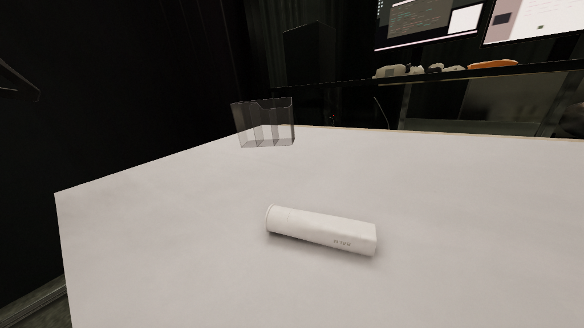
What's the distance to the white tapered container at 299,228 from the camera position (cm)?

approximately 14 centimetres

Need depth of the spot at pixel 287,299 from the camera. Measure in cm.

approximately 11 centimetres

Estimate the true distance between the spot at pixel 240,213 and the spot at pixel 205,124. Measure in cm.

approximately 129 centimetres

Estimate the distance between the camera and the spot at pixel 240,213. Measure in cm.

approximately 19 centimetres

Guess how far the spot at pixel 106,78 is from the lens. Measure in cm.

approximately 83 centimetres

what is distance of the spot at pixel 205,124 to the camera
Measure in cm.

approximately 127 centimetres

